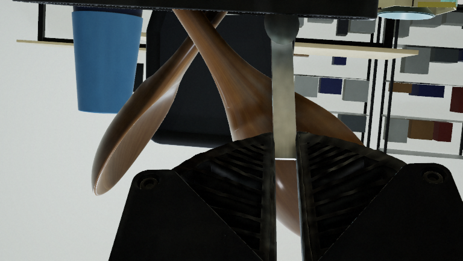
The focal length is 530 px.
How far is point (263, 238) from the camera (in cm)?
14.4
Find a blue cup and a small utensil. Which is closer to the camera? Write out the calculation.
Blue cup: at (110, 70), depth ≈ 53.8 cm
Small utensil: at (281, 61), depth ≈ 21.5 cm
Depths: 21.5 < 53.8
Answer: small utensil
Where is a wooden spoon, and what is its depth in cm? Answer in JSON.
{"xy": [119, 135], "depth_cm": 25.7}
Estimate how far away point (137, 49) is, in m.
0.560
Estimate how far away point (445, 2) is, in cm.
80.7
